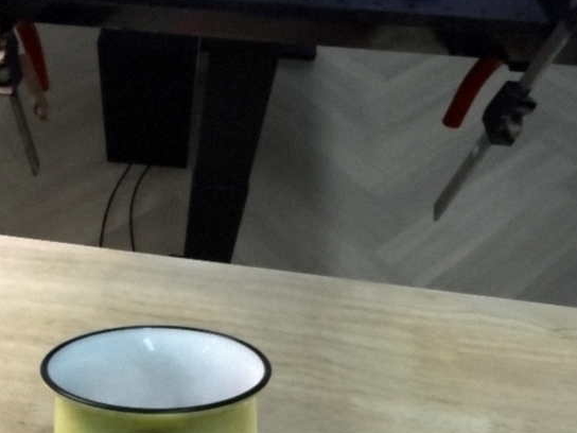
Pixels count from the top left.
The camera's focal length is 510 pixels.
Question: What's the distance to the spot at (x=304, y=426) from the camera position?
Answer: Approximately 0.313 m.

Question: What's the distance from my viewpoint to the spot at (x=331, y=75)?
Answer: Approximately 1.797 m.

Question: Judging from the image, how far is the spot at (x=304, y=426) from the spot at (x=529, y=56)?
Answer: Approximately 0.399 m.

